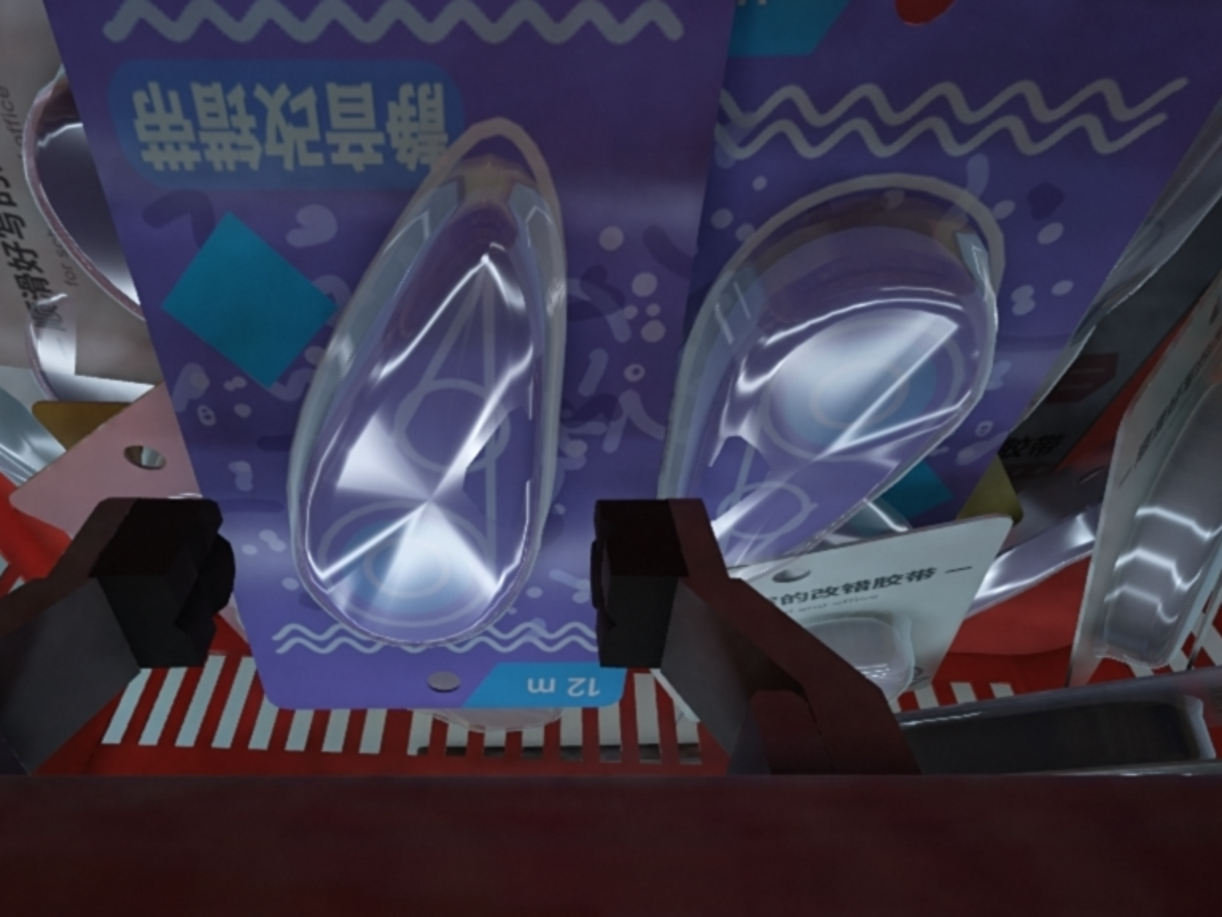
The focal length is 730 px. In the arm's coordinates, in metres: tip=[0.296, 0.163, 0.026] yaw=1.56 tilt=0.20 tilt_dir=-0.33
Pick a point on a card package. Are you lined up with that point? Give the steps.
Card package: at (1181, 440)
Going straight down, the gripper lands at: (422, 465)
Gap right in the image: about 0.146 m
Gap up in the image: about -0.017 m, ignoring height (the point only appears above the landing spot because of the viewpoint)
Image right, in the arm's axes = (cos(yaw), sin(yaw)) = (cos(1.56), sin(1.56)) = (0.011, 1.000)
Image up, in the arm's axes = (-sin(yaw), cos(yaw)) = (-1.000, 0.011)
Move = gap right * image right + gap up * image up = 0.146 * (0.011, 1.000) + (-0.017) * (-1.000, 0.011) = (0.019, 0.146) m
Target = tip + move = (0.296, 0.163) + (0.019, 0.146) = (0.315, 0.309) m
Distance to move = sqrt(0.019^2 + 0.146^2) = 0.147 m
Lined up (within 0.02 m)? 0.147 >= 0.02, so no
